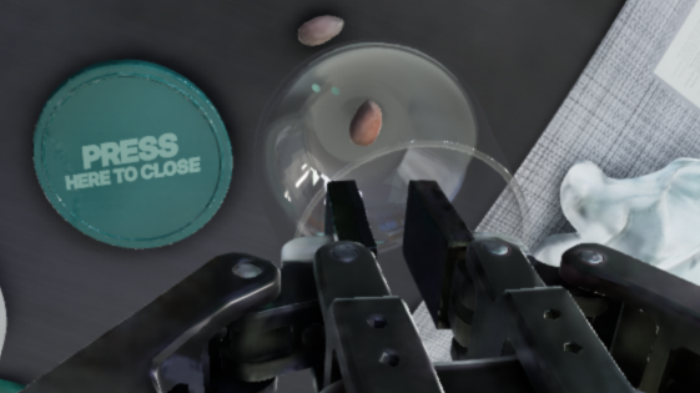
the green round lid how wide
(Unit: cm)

I'd put it at 8.7 cm.

